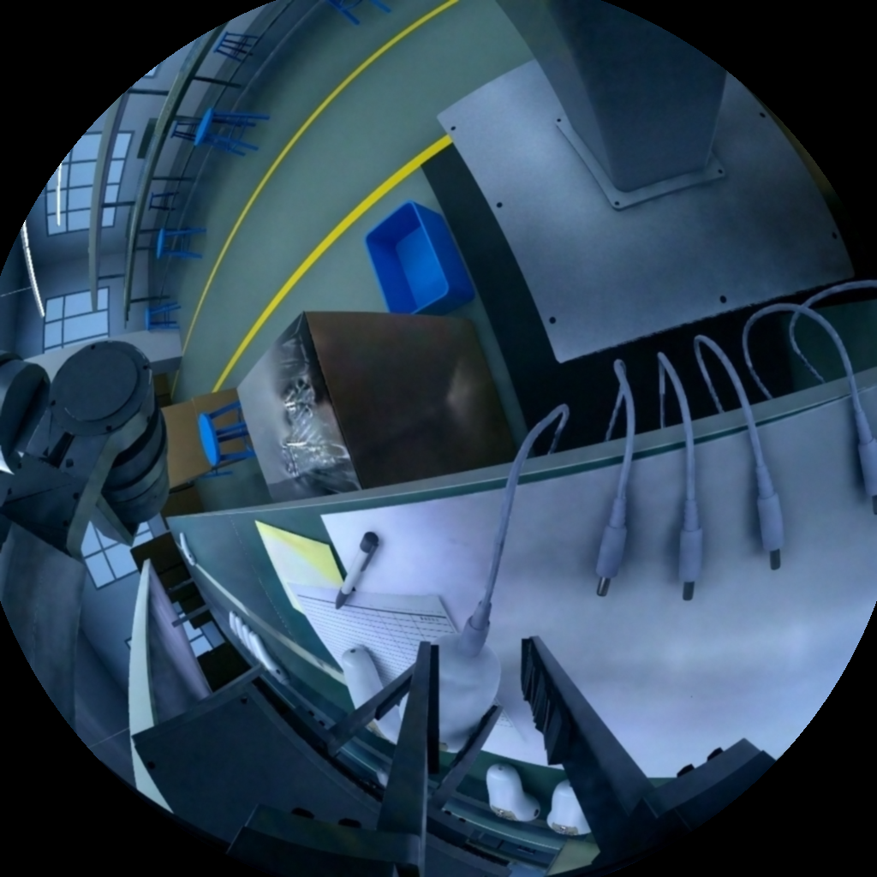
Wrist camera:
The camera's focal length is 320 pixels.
If we only count the gripper's forward direction, how far is the pen at x=360, y=560 from the fingertips?
13.9 cm

What is the vertical displacement of the white charging plug at x=474, y=632 from the gripper axis in the tool frame?
Up by 0.7 cm

Would the point at x=587, y=109 remain out ahead of the end effector after it moves 1 cm forward? True or false?
True

